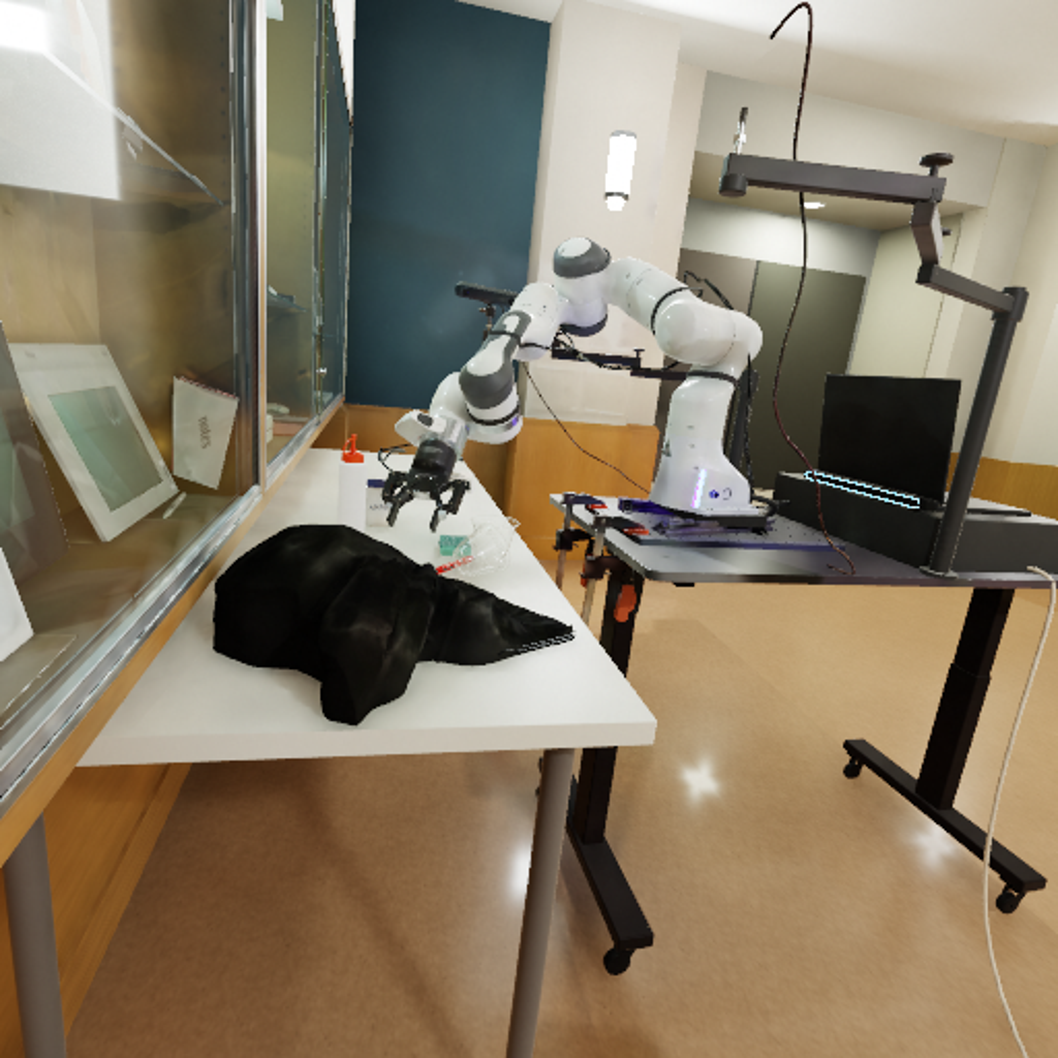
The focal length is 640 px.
Q: Measure the width of the clear cup at <488, 540> from the image.
A: Roughly 101 millimetres.
Q: Farther one, the laptop at <893, 416> or the clear cup at <488, 540>?
A: The laptop is farther.
